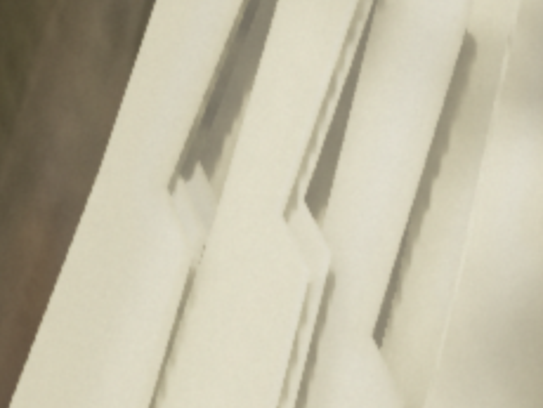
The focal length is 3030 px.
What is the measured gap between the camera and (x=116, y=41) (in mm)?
412

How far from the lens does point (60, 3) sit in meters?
0.391

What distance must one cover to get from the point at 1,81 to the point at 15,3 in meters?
0.011

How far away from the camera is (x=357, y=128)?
1.300 ft

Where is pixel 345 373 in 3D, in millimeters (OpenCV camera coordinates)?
(9, 21, 366)

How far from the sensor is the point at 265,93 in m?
0.395

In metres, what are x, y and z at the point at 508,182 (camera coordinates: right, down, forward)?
(0.030, -0.003, 0.385)

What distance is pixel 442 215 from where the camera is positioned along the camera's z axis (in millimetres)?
393

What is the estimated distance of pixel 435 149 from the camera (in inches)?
15.89

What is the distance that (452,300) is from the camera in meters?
0.375

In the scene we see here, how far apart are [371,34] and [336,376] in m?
0.062

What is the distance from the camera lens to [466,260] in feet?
1.233

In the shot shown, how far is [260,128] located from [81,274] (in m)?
0.036
